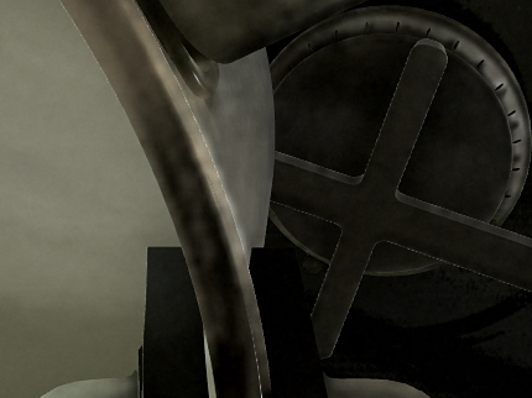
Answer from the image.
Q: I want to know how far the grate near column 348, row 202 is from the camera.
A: roughly 26.7 cm
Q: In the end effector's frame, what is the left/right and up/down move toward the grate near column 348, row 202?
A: right: 3.8 cm; down: 3.8 cm
